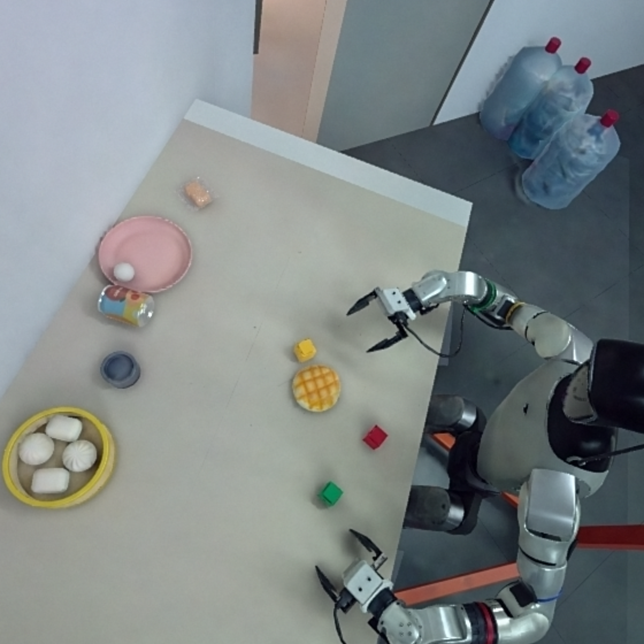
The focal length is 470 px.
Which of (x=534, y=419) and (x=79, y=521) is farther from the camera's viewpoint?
(x=79, y=521)

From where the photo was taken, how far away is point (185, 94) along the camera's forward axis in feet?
3.914

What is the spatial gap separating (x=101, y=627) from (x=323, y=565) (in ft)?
1.243

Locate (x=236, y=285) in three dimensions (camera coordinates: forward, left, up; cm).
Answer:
(105.0, 19.2, 8.1)

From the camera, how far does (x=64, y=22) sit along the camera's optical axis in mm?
697

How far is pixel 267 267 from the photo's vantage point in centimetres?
108.4

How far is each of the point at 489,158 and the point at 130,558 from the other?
2471 millimetres

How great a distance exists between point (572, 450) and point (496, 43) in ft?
7.112

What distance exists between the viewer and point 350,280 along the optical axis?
3.640 feet

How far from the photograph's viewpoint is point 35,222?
31.07 inches

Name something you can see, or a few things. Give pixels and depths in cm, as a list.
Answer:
- oval yellow baked good [320, 396]: 94.0 cm
- drink can [124, 298]: 92.1 cm

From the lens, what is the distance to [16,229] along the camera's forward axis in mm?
750

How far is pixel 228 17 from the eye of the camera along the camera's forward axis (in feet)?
4.235

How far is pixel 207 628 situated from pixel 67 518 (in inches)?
12.09

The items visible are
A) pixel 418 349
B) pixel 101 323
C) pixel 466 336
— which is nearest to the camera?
pixel 101 323

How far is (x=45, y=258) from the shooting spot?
85.3 centimetres

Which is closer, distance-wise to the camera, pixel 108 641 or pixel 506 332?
pixel 108 641

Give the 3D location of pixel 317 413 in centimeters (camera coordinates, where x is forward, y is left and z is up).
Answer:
(96.2, 0.8, -18.9)
